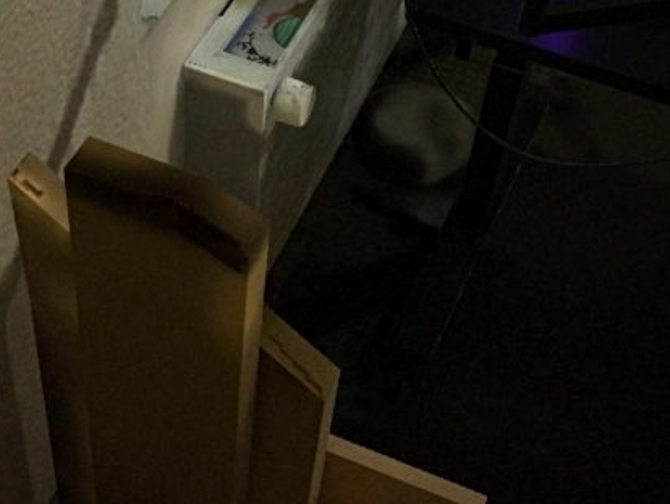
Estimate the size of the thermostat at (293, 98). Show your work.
Physical size ≈ 6.0 cm
Edge pixels: (285, 123), (299, 81)
Size in pixels = √((299 - 285)² + (123 - 81)²) = 44 px
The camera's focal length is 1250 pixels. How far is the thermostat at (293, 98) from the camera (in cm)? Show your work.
Distance = focal length · physical size / size in pixels = 1250 · 6.0 / 44 = 170.5 cm
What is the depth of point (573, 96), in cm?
255.3
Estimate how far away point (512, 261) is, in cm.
226.4
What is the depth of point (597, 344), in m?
2.146
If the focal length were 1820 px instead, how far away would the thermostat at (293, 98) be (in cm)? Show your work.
Distance = focal length · physical size / size in pixels = 1820 · 6.0 / 44 = 248.2 cm
